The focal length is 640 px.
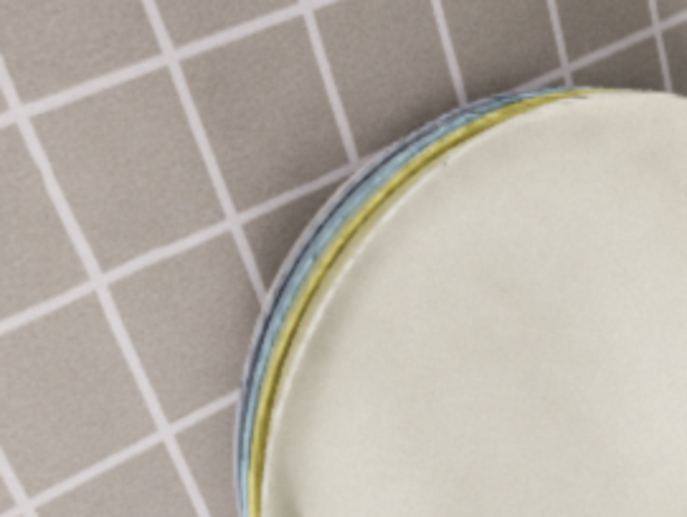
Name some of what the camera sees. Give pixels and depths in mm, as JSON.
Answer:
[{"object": "white plate", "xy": [660, 328], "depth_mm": 212}]

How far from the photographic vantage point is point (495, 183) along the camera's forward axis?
172 millimetres

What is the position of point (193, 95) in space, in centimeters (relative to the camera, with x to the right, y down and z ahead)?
(-3.9, -4.3, 15.7)

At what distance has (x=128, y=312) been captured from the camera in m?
0.167

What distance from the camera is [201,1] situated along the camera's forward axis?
0.494 ft

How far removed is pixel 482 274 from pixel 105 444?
11.1 cm

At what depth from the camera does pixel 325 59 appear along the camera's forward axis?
17.0 centimetres

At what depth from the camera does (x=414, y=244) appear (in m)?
0.166

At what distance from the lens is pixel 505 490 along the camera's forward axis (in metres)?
0.203

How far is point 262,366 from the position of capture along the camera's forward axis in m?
0.154

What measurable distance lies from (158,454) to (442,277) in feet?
0.302

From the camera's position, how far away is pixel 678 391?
0.223 metres

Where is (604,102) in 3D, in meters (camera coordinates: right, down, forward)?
(0.063, -0.040, 0.161)
